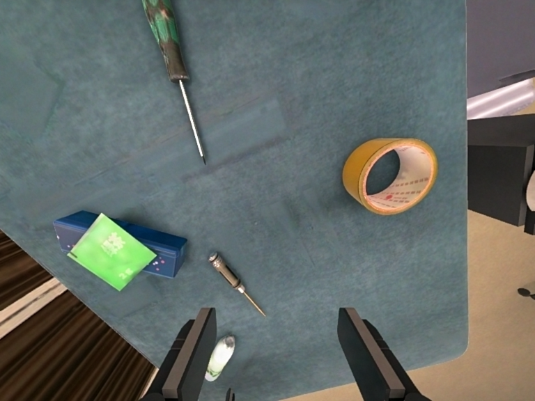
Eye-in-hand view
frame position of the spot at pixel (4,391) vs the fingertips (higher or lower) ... lower
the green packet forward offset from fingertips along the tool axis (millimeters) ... 132
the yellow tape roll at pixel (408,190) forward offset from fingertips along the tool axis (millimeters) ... 139
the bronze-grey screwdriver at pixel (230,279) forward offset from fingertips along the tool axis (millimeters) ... 176
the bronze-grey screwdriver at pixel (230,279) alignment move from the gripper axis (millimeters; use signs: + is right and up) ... [-70, -103]
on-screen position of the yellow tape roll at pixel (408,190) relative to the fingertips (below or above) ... above
